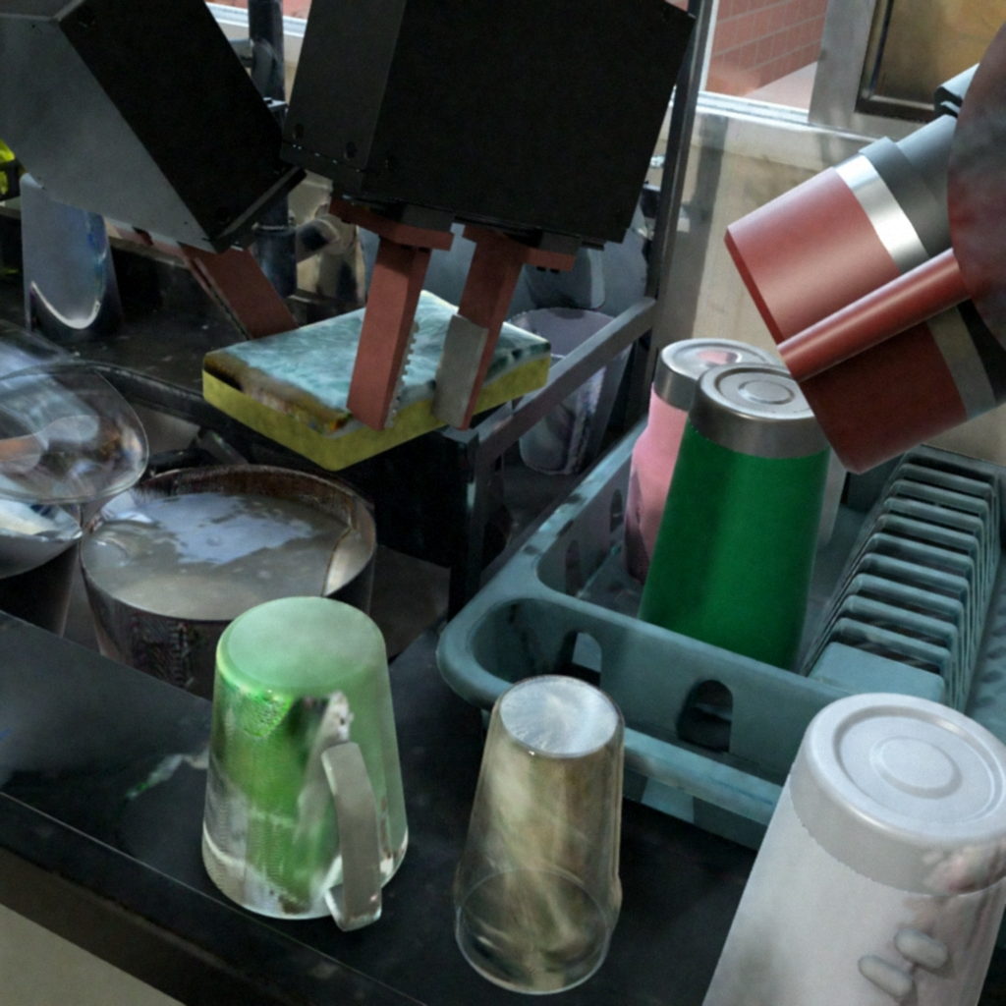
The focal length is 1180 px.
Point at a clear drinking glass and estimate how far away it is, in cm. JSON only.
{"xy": [522, 838], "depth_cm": 44.3}
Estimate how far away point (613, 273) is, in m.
0.829
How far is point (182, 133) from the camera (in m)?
0.373
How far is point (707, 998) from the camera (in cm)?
44.3
